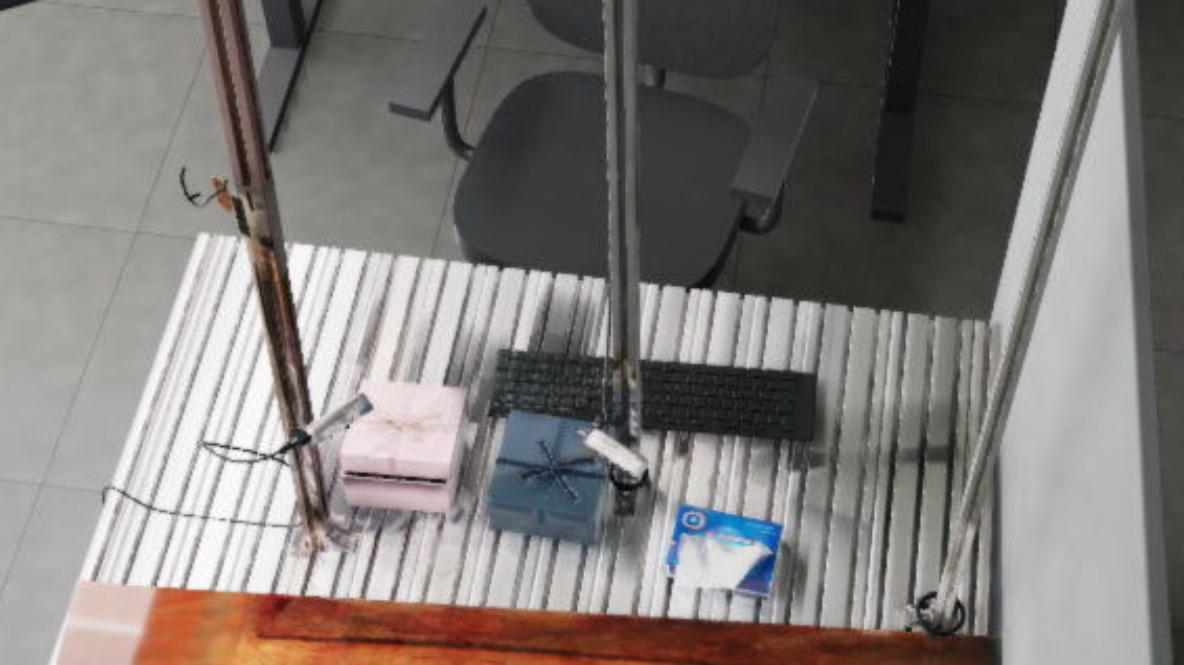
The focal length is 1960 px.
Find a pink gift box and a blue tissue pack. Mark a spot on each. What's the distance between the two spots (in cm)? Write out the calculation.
Pink gift box: pixel (434, 429), depth: about 263.9 cm
Blue tissue pack: pixel (745, 542), depth: about 258.9 cm
Gap across the image: about 44.2 cm
Depth gap = 263.9 - 258.9 = 5.0 cm
Total distance = sqrt(gap across the image^2 + depth gap^2) = sqrt(44.2^2 + 5.0^2) = 44.5 cm
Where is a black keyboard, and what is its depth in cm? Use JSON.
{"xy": [674, 396], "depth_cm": 275.1}
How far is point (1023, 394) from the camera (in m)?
2.533
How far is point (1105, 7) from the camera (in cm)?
162.6
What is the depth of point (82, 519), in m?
3.549
